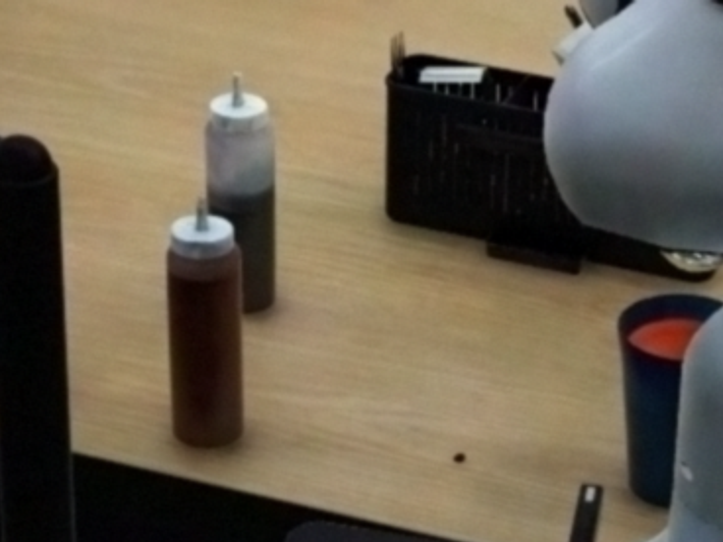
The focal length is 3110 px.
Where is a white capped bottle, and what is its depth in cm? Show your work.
Position in the image: (217, 305)
Edges: (169, 346), (243, 345)
Apparent span = sqrt((243 - 169)**2 + (346 - 345)**2) = 74 px
Real span ~ 4.8 cm
Distance from the camera = focal length * real span / apparent span = 3110 * 4.8 / 74 = 201.7 cm
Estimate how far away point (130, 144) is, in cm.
240.3
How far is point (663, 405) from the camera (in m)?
1.948
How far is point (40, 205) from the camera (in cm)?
127.7
